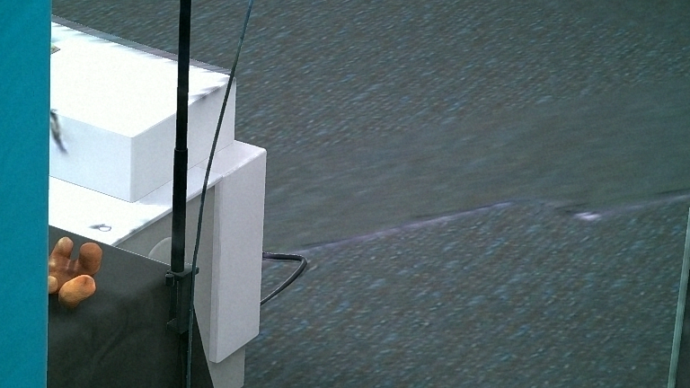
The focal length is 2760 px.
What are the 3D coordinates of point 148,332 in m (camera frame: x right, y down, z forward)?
(-0.222, 0.157, 3.123)

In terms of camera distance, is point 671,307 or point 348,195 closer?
point 671,307

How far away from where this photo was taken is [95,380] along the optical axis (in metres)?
3.057

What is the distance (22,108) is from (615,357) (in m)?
2.434

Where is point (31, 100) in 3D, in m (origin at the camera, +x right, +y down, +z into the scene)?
(-0.215, -0.065, 1.901)

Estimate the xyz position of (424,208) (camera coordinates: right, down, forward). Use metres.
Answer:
(0.134, 0.025, 4.674)

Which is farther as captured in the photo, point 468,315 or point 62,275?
point 468,315

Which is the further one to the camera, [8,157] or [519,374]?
[519,374]

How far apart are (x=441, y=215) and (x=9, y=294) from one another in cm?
274.5

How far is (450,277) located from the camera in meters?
4.443

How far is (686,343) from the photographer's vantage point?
11.902 feet

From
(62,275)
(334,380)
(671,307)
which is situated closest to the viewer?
(62,275)

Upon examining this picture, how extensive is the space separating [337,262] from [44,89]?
2.569m

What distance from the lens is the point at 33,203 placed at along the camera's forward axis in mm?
1936

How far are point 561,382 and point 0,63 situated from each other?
2380mm

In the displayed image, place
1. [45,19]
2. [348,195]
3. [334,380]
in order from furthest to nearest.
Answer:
[348,195], [334,380], [45,19]

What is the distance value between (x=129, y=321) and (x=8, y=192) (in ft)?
3.882

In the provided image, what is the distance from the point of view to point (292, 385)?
4082mm

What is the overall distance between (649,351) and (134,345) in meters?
1.344

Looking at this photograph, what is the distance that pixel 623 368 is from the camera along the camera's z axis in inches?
165.03

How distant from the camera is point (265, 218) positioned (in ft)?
15.098

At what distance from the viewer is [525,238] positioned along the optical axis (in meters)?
4.591

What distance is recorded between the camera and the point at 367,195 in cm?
471.1
